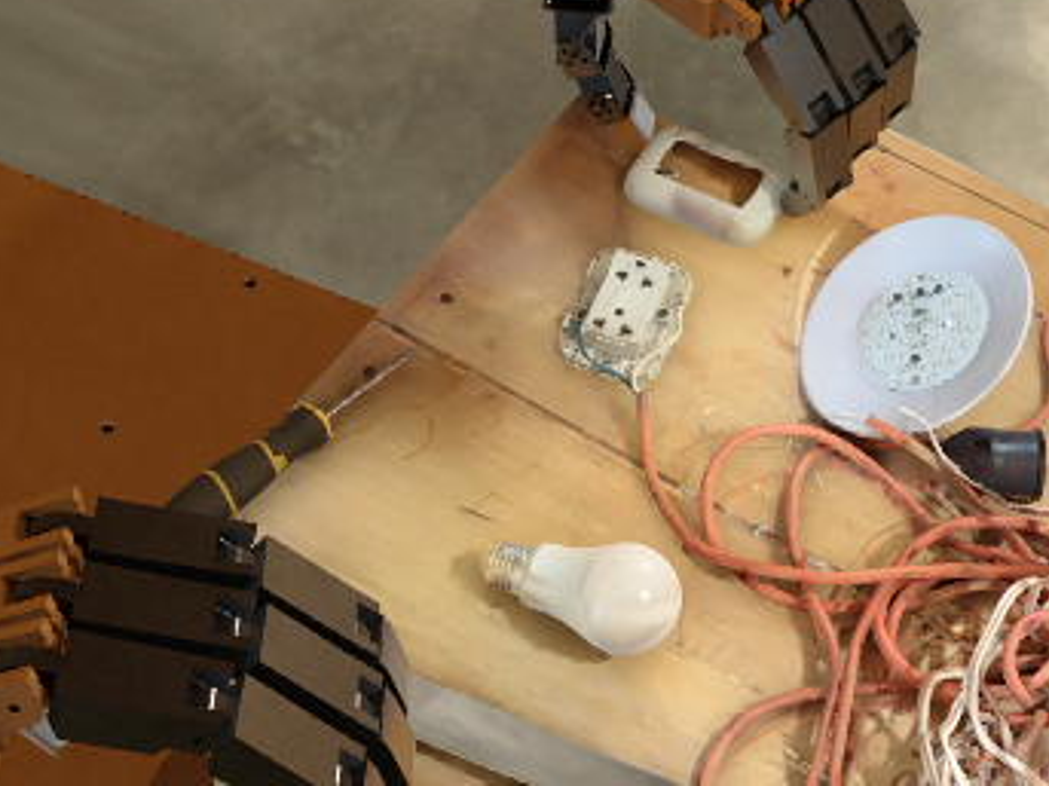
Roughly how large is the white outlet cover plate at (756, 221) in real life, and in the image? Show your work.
Real span ≈ 9.6 cm
Opposite edges: (639, 158), (776, 216)
Span in pixels = √((776 - 639)² + (216 - 158)²) = 149 px
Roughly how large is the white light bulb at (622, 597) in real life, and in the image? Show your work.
Real span ≈ 8.9 cm
Opposite edges: (519, 597), (682, 597)
Span in pixels = 682 - 519 = 163 px
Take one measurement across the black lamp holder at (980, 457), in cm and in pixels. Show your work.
Real span ≈ 5.5 cm
Opposite edges: (948, 460), (1045, 465)
Span in pixels = √((1045 - 948)² + (465 - 460)²) = 97 px
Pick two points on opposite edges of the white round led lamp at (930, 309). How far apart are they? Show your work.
Real span ≈ 15.4 cm
Opposite edges: (823, 418), (1005, 235)
Span in pixels = √((1005 - 823)² + (418 - 235)²) = 258 px
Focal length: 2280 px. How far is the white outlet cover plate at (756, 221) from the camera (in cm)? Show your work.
Depth = focal length · real span / span in pixels = 2280 · 9.6 / 149 = 146.9 cm
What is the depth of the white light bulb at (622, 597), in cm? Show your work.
Depth = focal length · real span / span in pixels = 2280 · 8.9 / 163 = 124.5 cm
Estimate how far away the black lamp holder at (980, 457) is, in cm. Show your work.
Depth = focal length · real span / span in pixels = 2280 · 5.5 / 97 = 129.3 cm
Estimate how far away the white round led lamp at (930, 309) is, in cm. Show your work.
Depth = focal length · real span / span in pixels = 2280 · 15.4 / 258 = 136.1 cm
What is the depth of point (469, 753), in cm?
117.8
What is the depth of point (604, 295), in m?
1.38
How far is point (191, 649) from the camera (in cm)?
88.6
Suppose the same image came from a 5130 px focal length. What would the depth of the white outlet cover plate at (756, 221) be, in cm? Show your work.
Depth = focal length · real span / span in pixels = 5130 · 9.6 / 149 = 330.5 cm
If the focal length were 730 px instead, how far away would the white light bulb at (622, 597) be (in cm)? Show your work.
Depth = focal length · real span / span in pixels = 730 · 8.9 / 163 = 39.9 cm
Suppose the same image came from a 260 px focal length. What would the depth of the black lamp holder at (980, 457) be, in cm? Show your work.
Depth = focal length · real span / span in pixels = 260 · 5.5 / 97 = 14.7 cm
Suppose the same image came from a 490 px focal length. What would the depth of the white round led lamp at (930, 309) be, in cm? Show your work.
Depth = focal length · real span / span in pixels = 490 · 15.4 / 258 = 29.2 cm
